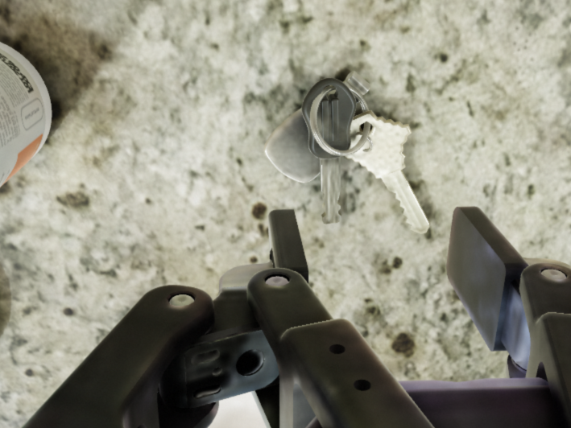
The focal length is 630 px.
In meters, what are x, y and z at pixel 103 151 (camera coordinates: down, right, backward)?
(-0.024, -0.070, -0.242)

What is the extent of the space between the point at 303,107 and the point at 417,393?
0.484 feet

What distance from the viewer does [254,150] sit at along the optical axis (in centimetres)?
24.5

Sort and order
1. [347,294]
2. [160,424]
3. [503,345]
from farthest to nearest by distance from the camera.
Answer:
[347,294], [503,345], [160,424]

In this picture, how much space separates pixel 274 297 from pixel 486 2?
0.537ft

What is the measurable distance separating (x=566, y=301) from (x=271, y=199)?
150mm

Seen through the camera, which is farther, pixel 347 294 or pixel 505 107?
pixel 347 294

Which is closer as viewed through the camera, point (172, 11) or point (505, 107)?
point (172, 11)

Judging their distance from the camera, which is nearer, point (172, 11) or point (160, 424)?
point (160, 424)

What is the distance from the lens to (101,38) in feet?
0.74

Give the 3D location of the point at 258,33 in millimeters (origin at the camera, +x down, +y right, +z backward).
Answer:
(-66, -10, -228)

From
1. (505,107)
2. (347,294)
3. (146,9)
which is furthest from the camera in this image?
(347,294)

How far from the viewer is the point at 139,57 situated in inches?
9.02

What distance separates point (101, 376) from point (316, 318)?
0.04 m

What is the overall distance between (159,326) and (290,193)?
0.15 metres

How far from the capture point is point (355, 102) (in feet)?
0.75

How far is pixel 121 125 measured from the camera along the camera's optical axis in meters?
0.24

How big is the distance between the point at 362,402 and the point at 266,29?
0.563 feet

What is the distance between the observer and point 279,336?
10.6 centimetres

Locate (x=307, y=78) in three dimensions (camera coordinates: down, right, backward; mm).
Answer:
(-51, 8, -235)

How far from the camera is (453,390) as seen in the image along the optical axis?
9.7cm

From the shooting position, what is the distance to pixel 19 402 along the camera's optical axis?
0.928 ft

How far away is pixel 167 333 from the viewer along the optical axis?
4.23 inches
